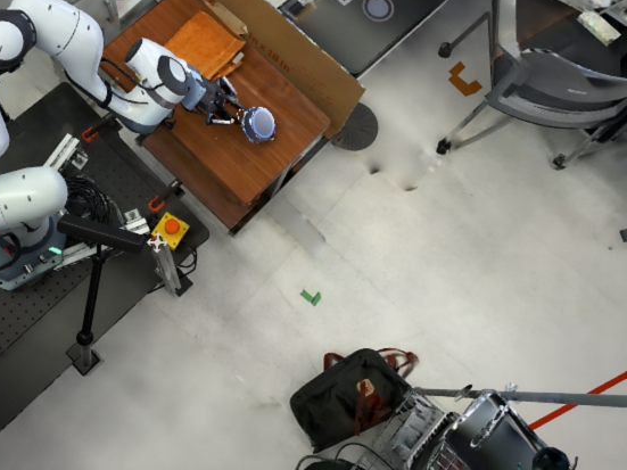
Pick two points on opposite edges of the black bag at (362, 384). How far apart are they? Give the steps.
Real size ≈ 49.9 cm
Edges: (296, 419), (415, 357)
Size in the image = sqrt((415 - 296)^2 + (419 - 357)^2) = 134 px
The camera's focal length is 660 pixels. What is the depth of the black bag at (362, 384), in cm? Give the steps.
Distance = focal length * real size / size in the image = 660 * 49.9 / 134 = 245.8 cm
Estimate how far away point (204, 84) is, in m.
1.620
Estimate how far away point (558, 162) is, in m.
2.687
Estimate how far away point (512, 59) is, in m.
2.092
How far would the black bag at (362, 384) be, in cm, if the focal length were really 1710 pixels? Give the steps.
Distance = focal length * real size / size in the image = 1710 * 49.9 / 134 = 636.8 cm
